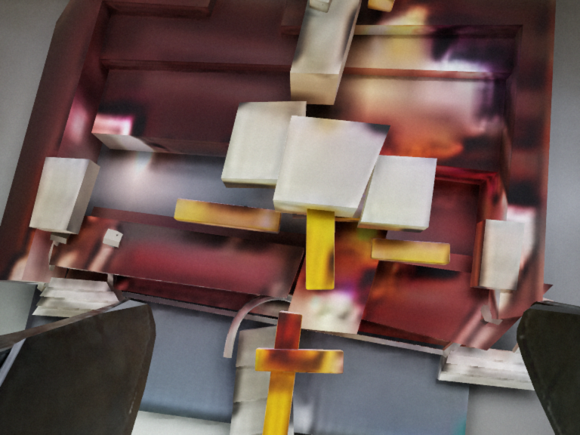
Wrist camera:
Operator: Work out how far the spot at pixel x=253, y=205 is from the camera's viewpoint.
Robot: 0.221 metres or so.
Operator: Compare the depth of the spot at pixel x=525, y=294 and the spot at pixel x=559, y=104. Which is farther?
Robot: The farther one is the spot at pixel x=559, y=104.
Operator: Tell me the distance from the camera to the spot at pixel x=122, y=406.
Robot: Somewhere near 0.099 metres.
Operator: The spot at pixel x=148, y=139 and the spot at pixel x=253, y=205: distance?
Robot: approx 0.052 metres
